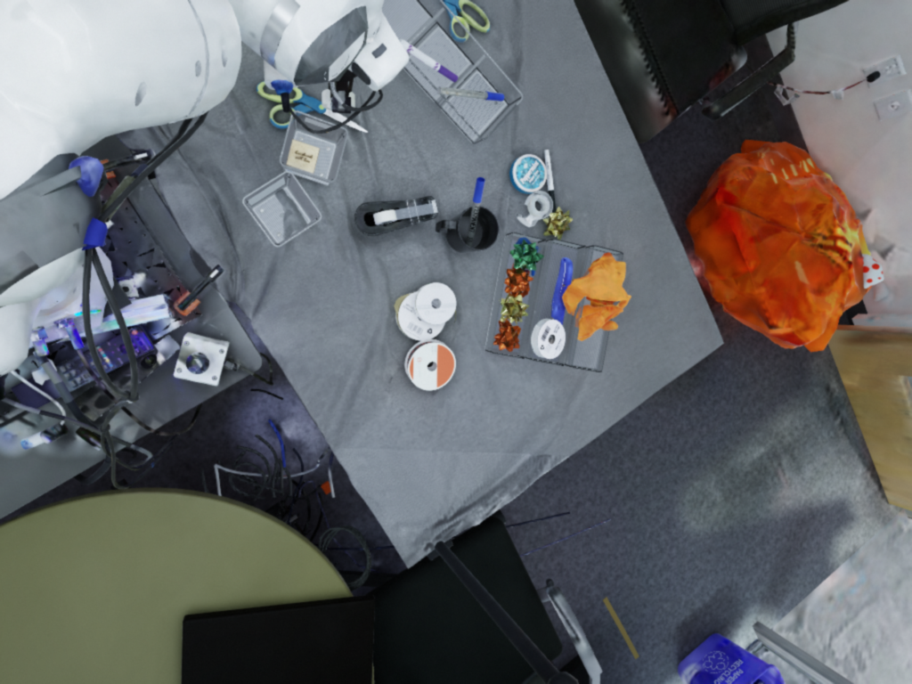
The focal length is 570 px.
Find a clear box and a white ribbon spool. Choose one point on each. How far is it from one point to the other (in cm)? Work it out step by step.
Clear box: pixel (271, 214), depth ≈ 105.5 cm
White ribbon spool: pixel (415, 328), depth ≈ 113.8 cm
Difference in the image plane ≈ 33.4 cm
Depth difference = 113.8 − 105.5 = 8.3 cm
Straight-line distance = √(difference in the image plane² + depth difference²) = √(33.4² + 8.3²) = 34.4 cm
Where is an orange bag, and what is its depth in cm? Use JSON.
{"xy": [771, 241], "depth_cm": 191.9}
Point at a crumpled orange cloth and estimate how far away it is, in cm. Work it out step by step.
Position in the image: (602, 279)
Edge pixels: (589, 268), (610, 330)
Size in pixels = √((610 − 589)² + (330 − 268)²) = 65 px
Actual size ≈ 13.4 cm
Distance = focal length × actual size ÷ size in pixels = 570 × 13.4 ÷ 65 = 117.5 cm
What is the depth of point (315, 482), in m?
1.830
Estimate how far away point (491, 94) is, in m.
1.149
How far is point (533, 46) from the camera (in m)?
1.200
